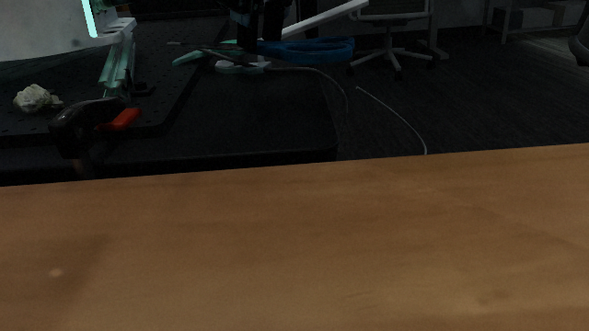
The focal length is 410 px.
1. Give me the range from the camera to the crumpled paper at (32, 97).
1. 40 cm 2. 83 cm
1
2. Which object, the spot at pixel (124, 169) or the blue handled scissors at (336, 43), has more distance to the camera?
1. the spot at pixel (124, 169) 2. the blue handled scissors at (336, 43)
2
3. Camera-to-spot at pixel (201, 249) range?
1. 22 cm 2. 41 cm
1
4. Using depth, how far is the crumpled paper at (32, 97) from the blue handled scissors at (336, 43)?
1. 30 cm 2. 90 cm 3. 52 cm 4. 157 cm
1
